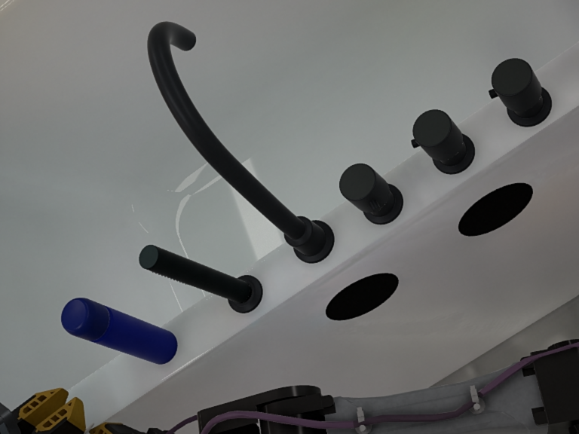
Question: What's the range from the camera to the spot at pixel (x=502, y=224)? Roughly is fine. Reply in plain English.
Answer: In camera coordinates, the spot at pixel (x=502, y=224) has a depth of 128 cm.

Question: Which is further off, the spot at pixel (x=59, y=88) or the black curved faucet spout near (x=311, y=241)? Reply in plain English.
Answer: Depth comparison of the spot at pixel (x=59, y=88) and the black curved faucet spout near (x=311, y=241): the farther is the spot at pixel (x=59, y=88).

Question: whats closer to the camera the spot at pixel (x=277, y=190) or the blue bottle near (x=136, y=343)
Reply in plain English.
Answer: Of the two, the spot at pixel (x=277, y=190) and the blue bottle near (x=136, y=343), the one nearest the camera is the blue bottle near (x=136, y=343).

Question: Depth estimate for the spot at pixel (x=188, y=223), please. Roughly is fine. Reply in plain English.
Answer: The distance from the camera to the spot at pixel (x=188, y=223) is 191 cm.

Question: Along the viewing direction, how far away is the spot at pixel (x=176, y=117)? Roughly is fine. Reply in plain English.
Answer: The camera is separated from the spot at pixel (x=176, y=117) by 102 cm.

